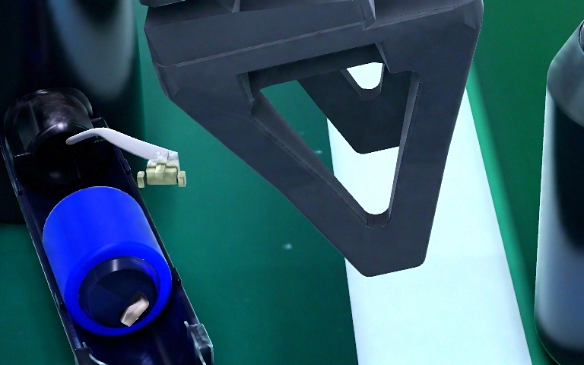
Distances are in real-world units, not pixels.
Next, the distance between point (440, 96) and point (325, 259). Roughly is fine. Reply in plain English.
Estimated: 9 in.
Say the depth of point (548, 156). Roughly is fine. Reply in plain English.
Somewhere near 23 in.
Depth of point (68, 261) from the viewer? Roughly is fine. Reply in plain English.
22 in or so.
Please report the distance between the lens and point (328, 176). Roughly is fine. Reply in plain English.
18 in from the camera.
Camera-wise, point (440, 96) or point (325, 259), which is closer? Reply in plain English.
Point (440, 96), by the look of it.
